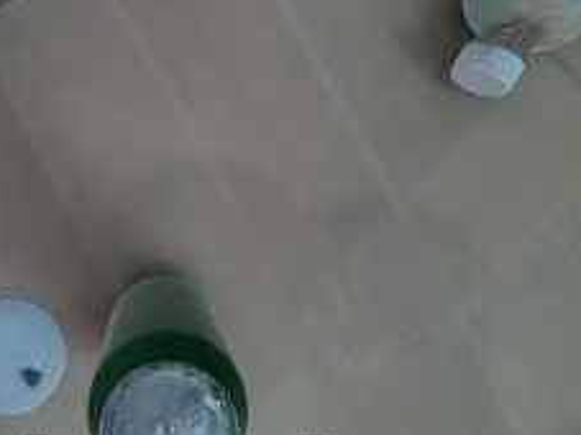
Quick one: depth of the white round disc at x=24, y=364? Use m. Just the number.
=> 0.252
Quick one: depth of pixel x=451, y=328? Use m. Just the number.
=> 0.335
Quick one: depth of the green drink can at x=188, y=405? Use m. Just the number.
=> 0.175
